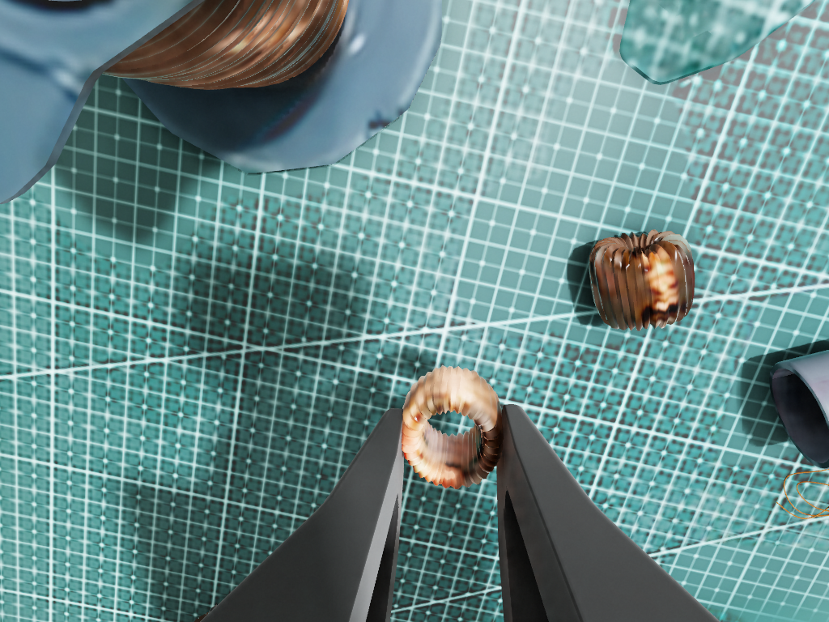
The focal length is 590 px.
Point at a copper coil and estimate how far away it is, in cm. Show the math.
Position in the image: (463, 391)
Edge pixels: (450, 485), (454, 368)
Size in pixels = sqrt((454 - 450)**2 + (485 - 368)**2) = 117 px
Actual size ~ 2.1 cm
Distance from the camera = focal length * actual size / size in pixels = 590 * 2.1 / 117 = 10.6 cm
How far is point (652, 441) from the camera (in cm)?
15.9
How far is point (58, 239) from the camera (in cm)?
14.8
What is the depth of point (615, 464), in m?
0.16
